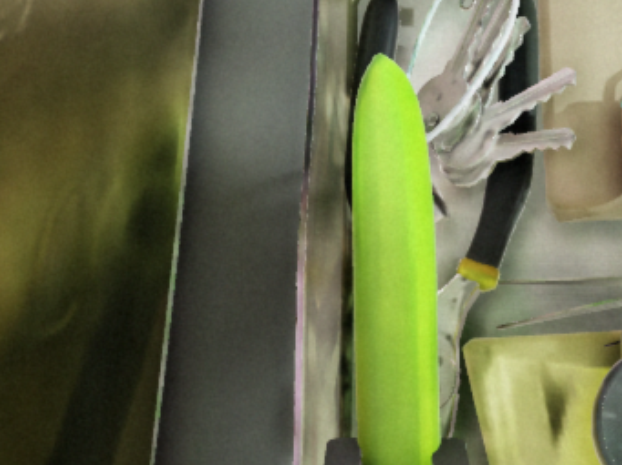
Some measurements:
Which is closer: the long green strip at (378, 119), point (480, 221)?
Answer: The long green strip at (378, 119)
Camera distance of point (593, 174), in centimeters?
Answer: 24.8 centimeters
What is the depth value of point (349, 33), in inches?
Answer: 12.1 inches
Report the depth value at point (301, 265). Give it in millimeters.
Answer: 243 millimeters
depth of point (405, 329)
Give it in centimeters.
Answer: 18.8 centimeters
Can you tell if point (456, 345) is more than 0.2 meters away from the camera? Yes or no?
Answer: Yes
